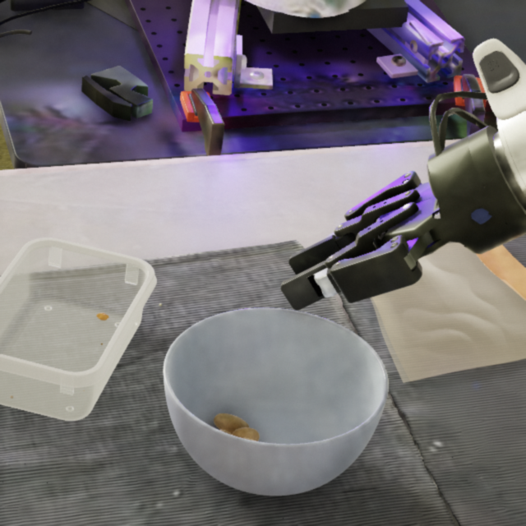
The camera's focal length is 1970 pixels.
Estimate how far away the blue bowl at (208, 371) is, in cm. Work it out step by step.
True size: about 15.0 cm
Opposite edges: (167, 401), (385, 401)
Apparent size = 385 - 167 = 218 px
Distance from the camera = focal length * true size / apparent size = 1970 * 15.0 / 218 = 135.6 cm
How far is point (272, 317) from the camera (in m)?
1.367
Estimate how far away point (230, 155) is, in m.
1.676
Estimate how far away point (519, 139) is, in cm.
125.9
